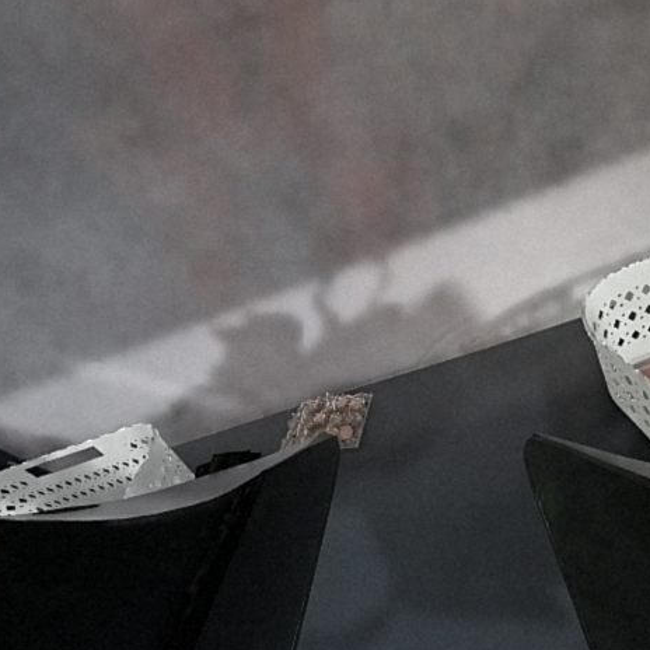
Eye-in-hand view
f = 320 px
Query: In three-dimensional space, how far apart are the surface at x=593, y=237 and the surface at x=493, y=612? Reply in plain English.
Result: 27.0 centimetres or so.
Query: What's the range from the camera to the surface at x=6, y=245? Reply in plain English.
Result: Somewhere near 30.7 centimetres.
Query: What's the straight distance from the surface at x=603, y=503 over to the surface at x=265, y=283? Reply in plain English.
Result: Roughly 26.6 centimetres in a straight line.
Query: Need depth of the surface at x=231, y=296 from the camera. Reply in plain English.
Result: Around 30.0 centimetres.
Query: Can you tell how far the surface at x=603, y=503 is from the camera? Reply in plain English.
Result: 4.9 centimetres or so.
